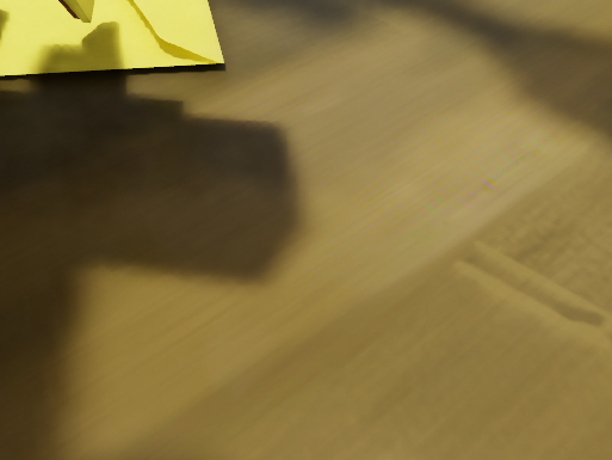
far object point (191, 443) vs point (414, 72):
point (414, 72)
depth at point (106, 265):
29.8 centimeters
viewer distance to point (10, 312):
28.0 centimeters
